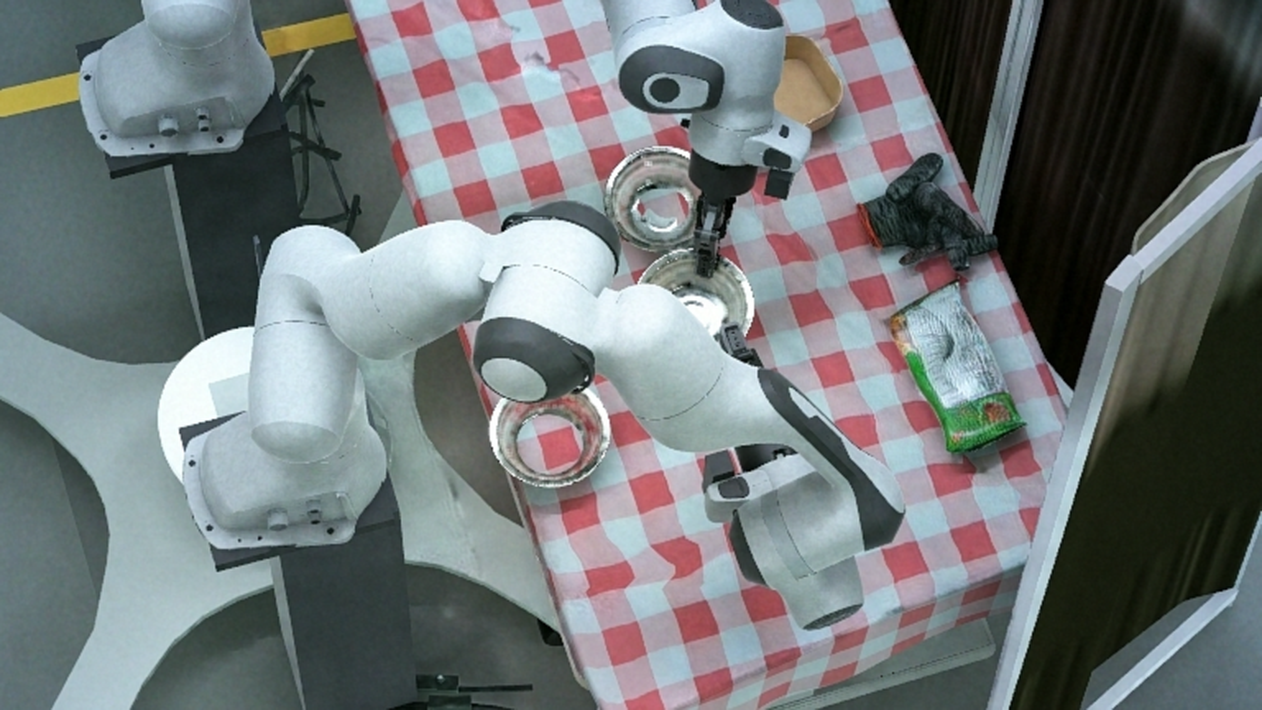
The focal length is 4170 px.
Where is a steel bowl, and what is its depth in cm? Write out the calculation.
Pixel: (595, 433)
Opposite edges: (491, 447), (609, 433)
Span in pixels = √((609 − 491)² + (447 − 433)²) = 119 px
Physical span ≈ 13.1 cm
Distance = focal length × physical span / span in pixels = 4170 × 13.1 / 119 = 459.1 cm
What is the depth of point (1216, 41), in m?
4.38
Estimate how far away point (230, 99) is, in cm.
472.0
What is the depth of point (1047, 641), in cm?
478.5
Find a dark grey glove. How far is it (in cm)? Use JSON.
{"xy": [942, 224], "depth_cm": 474.8}
